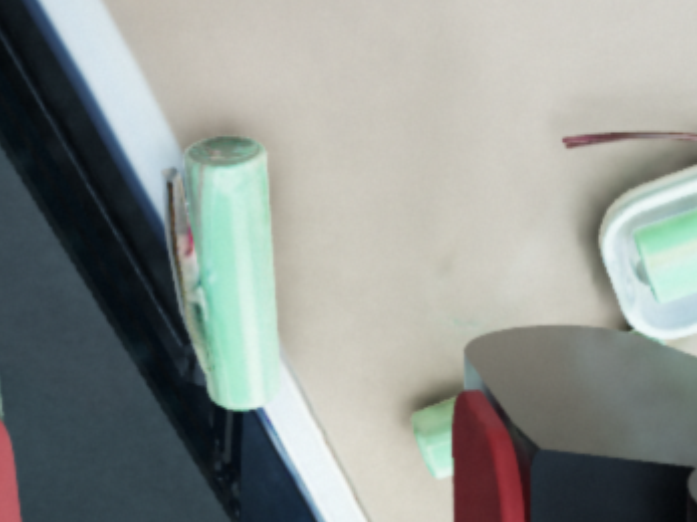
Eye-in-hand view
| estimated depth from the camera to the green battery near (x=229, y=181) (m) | 0.180 |
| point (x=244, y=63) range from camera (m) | 0.185 |
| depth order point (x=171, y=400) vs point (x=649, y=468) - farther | point (x=171, y=400) |
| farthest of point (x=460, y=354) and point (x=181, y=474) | point (x=181, y=474) |
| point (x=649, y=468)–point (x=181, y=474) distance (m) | 0.510 |
